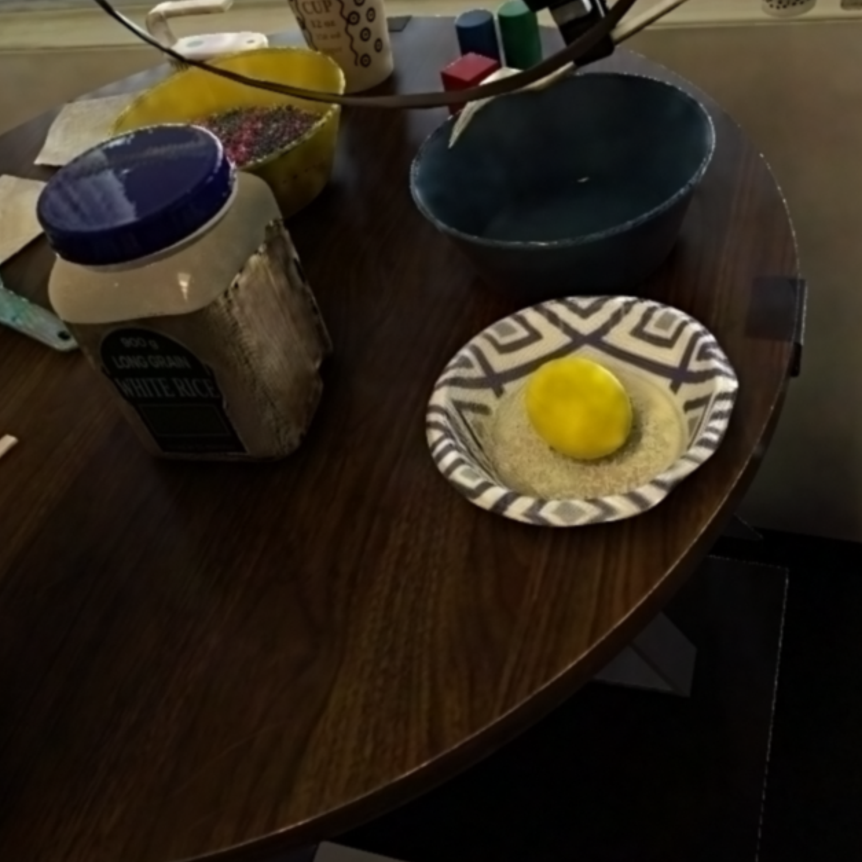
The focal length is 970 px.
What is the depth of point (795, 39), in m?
1.114
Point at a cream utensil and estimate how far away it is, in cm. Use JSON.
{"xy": [653, 11], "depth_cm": 47.4}
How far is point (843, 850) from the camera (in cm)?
133.1
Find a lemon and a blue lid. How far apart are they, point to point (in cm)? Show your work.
Lemon: pixel (593, 399), depth ≈ 45.2 cm
Blue lid: pixel (83, 212), depth ≈ 44.1 cm
Gap in the image plane ≈ 24.9 cm
Depth gap = 45.2 - 44.1 = 1.1 cm
Distance = √(gap in the image plane² + depth gap²) = √(24.9² + 1.1²) = 24.9 cm
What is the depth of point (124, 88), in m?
0.899
